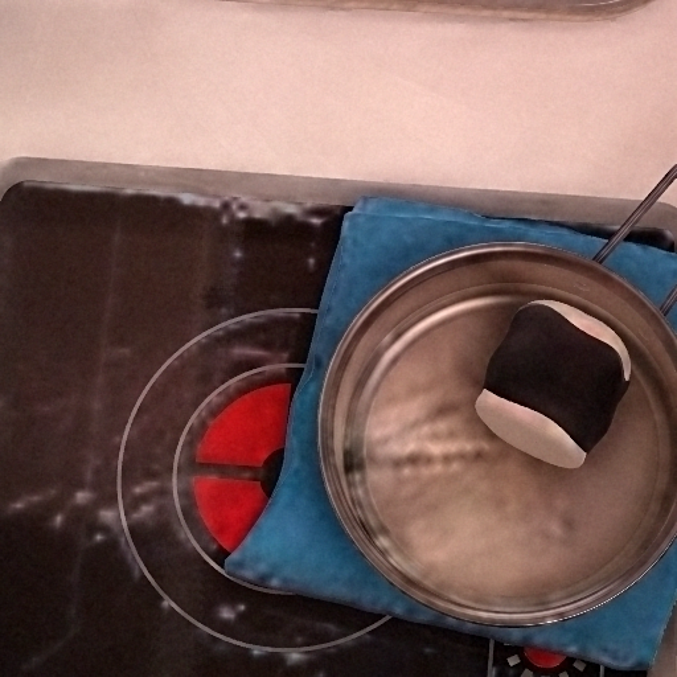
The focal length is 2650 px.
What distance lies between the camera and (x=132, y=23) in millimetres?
731

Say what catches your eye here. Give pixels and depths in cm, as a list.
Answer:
- sushi [544,410]: 65.9 cm

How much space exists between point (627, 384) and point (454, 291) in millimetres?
52

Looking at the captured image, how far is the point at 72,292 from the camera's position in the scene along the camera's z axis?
71.0 cm

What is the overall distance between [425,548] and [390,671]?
3.3cm

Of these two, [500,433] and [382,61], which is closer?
[500,433]

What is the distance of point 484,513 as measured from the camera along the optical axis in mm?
683

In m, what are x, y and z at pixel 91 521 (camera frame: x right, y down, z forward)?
(-0.065, 0.048, 0.695)

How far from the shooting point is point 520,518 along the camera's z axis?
682 mm

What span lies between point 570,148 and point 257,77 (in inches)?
3.46

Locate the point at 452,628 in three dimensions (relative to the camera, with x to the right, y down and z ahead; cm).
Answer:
(2.9, 7.4, 67.9)

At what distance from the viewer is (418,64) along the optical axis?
0.725 metres

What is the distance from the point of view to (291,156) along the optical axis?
720 mm

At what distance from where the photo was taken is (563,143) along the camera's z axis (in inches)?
28.24

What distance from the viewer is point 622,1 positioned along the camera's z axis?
2.364ft

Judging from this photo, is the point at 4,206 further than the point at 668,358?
Yes

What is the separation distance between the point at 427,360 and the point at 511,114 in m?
0.075

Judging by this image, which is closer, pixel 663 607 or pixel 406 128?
pixel 663 607
